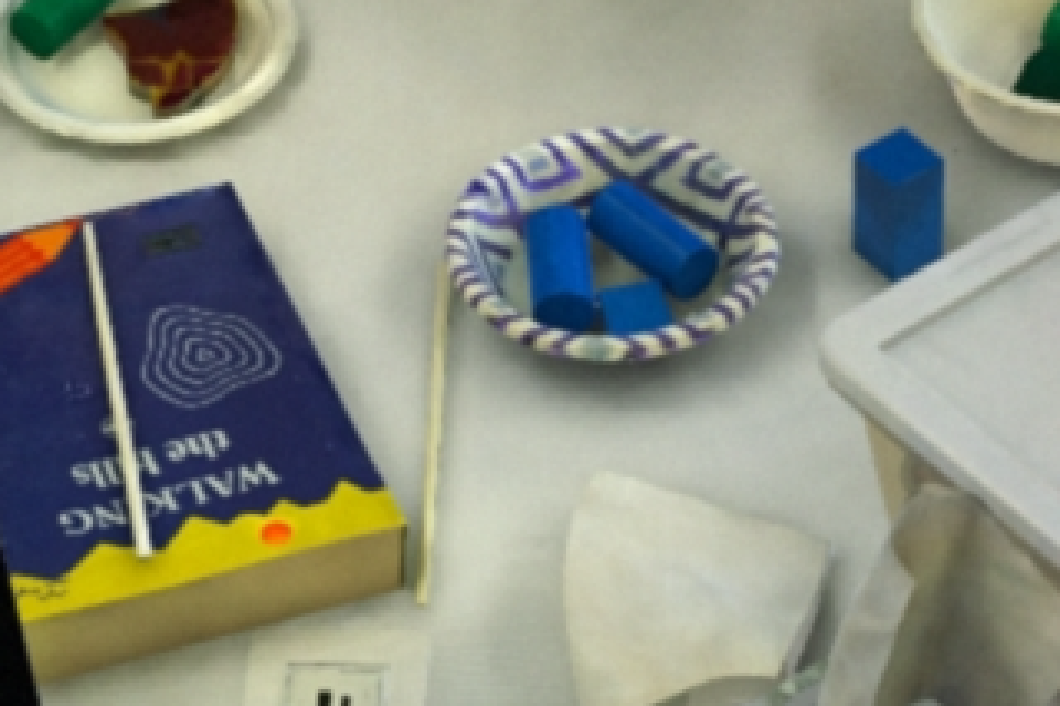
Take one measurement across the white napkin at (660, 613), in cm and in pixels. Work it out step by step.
Actual span ≈ 10.5 cm
Edge pixels: (563, 584), (801, 655)
Span in the image = √((801 - 563)² + (655 - 584)²) = 248 px
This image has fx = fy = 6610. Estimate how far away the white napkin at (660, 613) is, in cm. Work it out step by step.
Distance = focal length × actual span / span in the image = 6610 × 10.5 / 248 = 279.9 cm
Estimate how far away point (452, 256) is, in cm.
298.8
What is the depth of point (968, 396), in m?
2.781
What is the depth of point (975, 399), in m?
2.779
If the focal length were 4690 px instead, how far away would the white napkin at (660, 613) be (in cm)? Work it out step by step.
Distance = focal length × actual span / span in the image = 4690 × 10.5 / 248 = 198.6 cm
